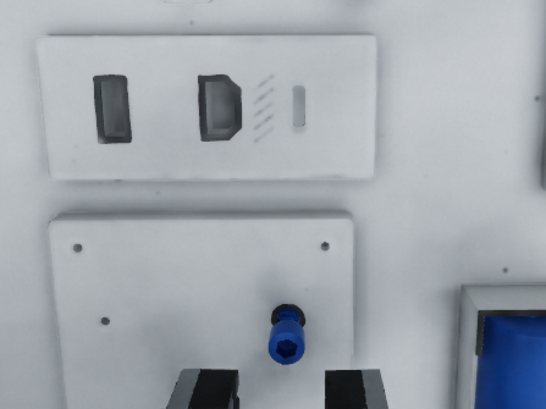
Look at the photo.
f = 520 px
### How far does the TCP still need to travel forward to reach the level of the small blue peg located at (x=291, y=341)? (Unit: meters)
roughly 0.039 m

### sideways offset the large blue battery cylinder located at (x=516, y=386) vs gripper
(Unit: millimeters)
right 78 mm

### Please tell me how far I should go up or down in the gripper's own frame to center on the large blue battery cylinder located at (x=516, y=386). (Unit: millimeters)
down 23 mm

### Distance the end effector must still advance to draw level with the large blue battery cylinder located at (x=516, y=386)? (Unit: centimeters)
roughly 3.2 cm

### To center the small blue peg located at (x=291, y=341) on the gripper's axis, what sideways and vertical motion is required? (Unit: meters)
right 0.001 m / down 0.011 m

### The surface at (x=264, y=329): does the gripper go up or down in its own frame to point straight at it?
down

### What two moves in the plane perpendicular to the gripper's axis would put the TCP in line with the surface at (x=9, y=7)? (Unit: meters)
left 0.098 m / up 0.104 m

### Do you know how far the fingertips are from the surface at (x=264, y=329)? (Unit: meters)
roughly 0.056 m

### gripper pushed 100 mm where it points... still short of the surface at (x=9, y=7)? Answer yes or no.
no

